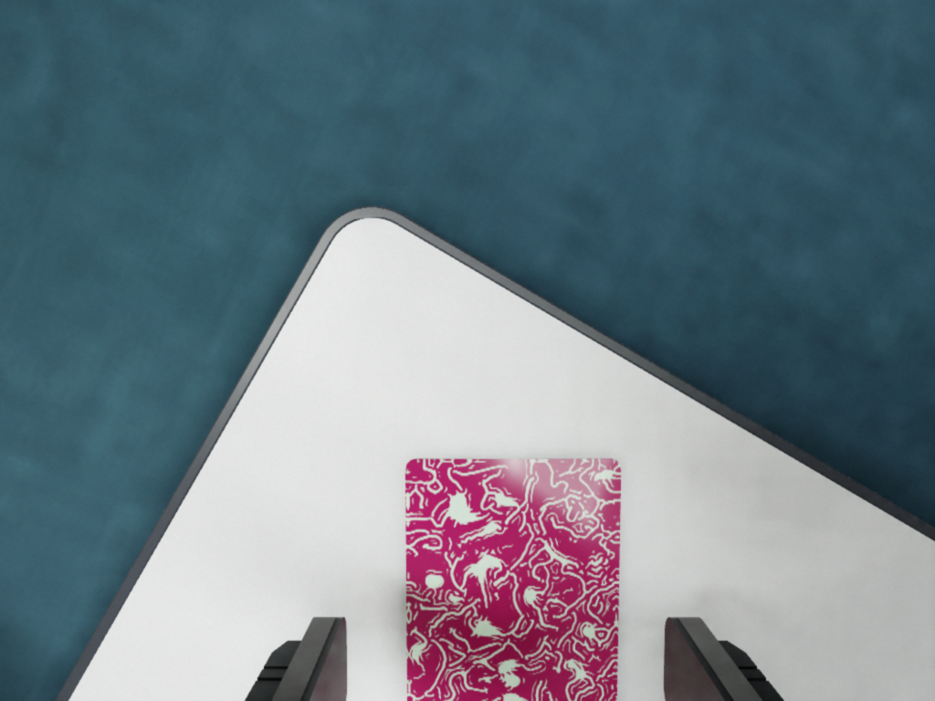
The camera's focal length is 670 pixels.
<question>How far in front of the tool tip does point (416, 302) sit along the gripper's axis, ignoring sideways offset (cm)?</question>
<answer>2.5 centimetres</answer>
<question>Along the line the hand is pointing, how far ahead of the fingertips does point (530, 477) lie (cm)?</question>
<answer>2.3 centimetres</answer>
<question>What's the end-effector-frame vertical offset between the gripper's line and point (530, 477) (cm)?</question>
<answer>Up by 3.5 centimetres</answer>
